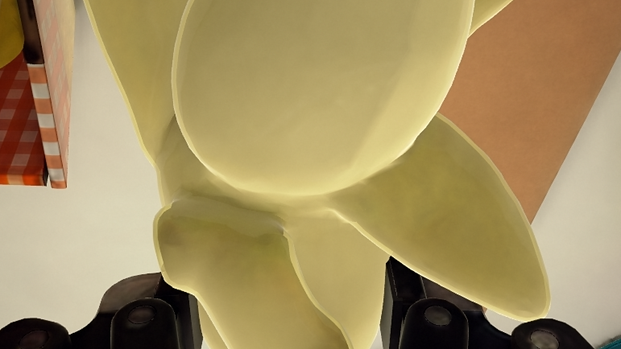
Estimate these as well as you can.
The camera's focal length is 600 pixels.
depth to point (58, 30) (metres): 0.212
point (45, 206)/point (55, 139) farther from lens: point (45, 206)
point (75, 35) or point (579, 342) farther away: point (75, 35)
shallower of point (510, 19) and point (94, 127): point (510, 19)
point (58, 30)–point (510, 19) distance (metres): 0.180
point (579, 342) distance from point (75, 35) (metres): 0.245
